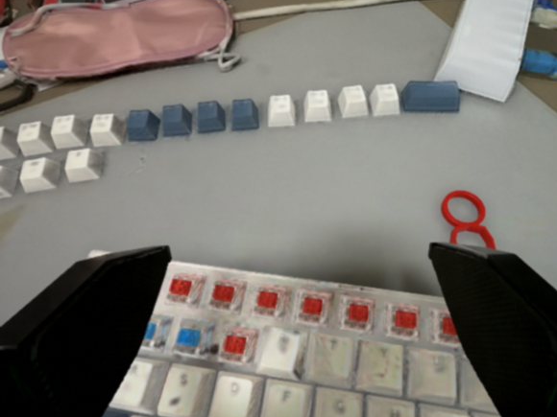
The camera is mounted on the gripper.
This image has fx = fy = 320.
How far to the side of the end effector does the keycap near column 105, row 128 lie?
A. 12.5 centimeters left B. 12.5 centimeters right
A. 12.5 centimeters left
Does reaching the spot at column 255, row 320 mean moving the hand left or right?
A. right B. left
B. left
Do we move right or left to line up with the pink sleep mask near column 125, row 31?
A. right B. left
B. left
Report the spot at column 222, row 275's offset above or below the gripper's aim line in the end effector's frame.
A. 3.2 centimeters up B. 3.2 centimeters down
B. 3.2 centimeters down
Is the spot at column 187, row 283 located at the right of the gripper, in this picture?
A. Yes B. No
B. No
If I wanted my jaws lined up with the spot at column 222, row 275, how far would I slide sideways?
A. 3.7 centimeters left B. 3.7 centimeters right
A. 3.7 centimeters left
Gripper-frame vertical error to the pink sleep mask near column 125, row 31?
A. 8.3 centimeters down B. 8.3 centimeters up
B. 8.3 centimeters up
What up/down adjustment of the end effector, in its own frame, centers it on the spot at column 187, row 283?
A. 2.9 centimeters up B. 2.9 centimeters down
B. 2.9 centimeters down
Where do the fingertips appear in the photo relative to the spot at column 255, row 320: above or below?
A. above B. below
A. above
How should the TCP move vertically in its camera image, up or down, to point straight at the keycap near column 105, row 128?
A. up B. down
A. up
